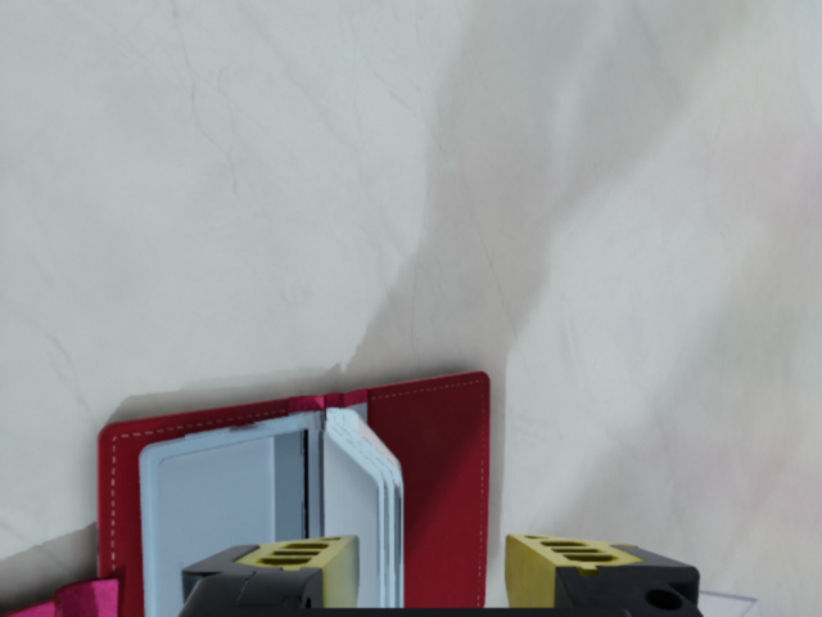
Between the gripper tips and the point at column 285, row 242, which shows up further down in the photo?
The gripper tips
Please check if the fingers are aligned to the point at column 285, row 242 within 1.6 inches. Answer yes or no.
No
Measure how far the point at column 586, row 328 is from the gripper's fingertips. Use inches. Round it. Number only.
7
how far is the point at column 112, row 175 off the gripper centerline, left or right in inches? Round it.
left 3
